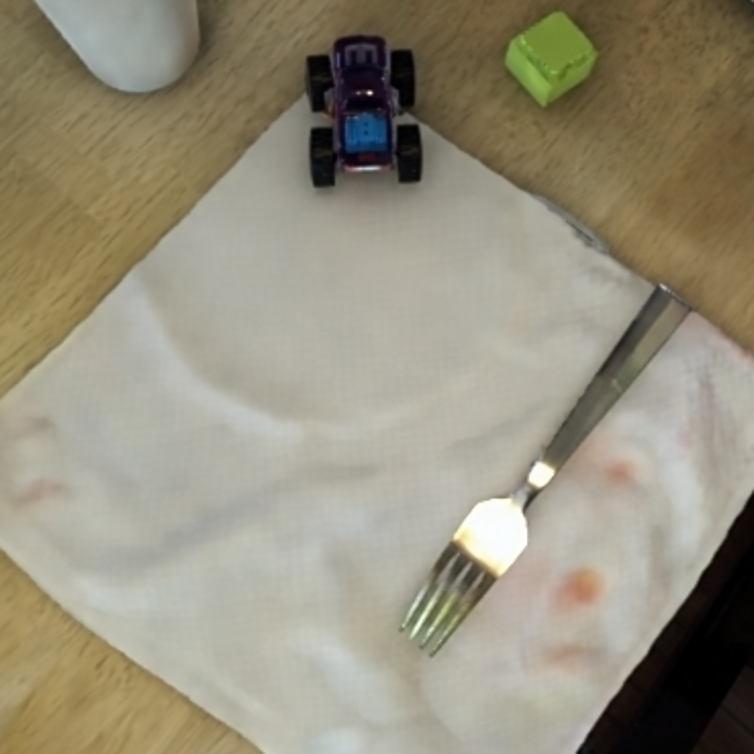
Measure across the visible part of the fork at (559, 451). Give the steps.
Real size ≈ 19.9 cm
Opposite edges: (409, 639), (680, 300)
Size in the image = sqrt((680 - 409)^2 + (639 - 300)^2) = 434 px
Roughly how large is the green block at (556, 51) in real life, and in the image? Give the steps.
Real size ≈ 3.7 cm
Opposite edges: (520, 81), (581, 32)
Size in the image = sqrt((581 - 520)^2 + (81 - 32)^2) = 78 px
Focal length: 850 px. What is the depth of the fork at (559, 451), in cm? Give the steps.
Depth = focal length * real size / size in the image = 850 * 19.9 / 434 = 39.0 cm
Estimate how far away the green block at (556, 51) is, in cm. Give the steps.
Depth = focal length * real size / size in the image = 850 * 3.7 / 78 = 40.3 cm
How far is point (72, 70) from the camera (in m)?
0.430
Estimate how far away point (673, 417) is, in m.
0.388
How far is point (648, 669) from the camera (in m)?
1.231
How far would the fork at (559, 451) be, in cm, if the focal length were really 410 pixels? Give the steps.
Depth = focal length * real size / size in the image = 410 * 19.9 / 434 = 18.8 cm
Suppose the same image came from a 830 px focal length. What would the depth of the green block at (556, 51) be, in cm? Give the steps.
Depth = focal length * real size / size in the image = 830 * 3.7 / 78 = 39.4 cm
